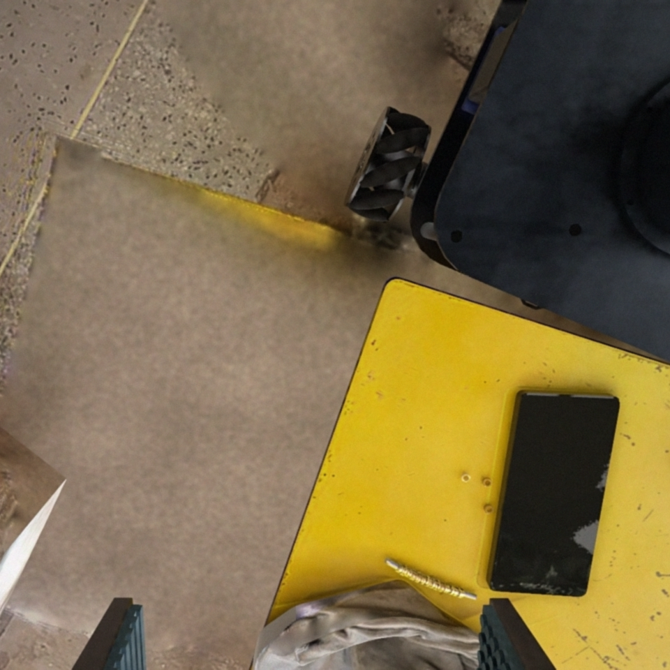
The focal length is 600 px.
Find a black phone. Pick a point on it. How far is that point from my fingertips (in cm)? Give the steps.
Where the fingertips would meet: pixel (309, 605), depth: about 16.8 cm
Black phone: pixel (557, 463), depth: about 40.4 cm
Ahead = object depth - fingertip depth = 40.4 - 16.8 = 23.6 cm
Right of the fingertips: about 17.3 cm
Down from the fingertips: about 1.0 cm
Distance = sqrt(ahead^2 + right^2 + down^2) = sqrt(23.6^2 + 17.3^2 + 1.0^2) = 29.3 cm
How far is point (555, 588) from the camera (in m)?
0.425
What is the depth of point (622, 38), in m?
0.583
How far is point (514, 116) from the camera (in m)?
0.599
